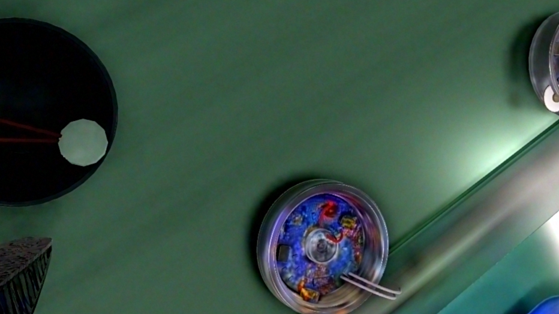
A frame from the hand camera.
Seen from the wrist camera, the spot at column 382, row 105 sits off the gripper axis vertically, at 0.6 centimetres up.
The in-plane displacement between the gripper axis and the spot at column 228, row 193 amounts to 4.5 centimetres to the right and 4.0 centimetres down.
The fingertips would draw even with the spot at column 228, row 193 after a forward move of 9.0 centimetres.
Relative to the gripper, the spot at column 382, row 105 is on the right.
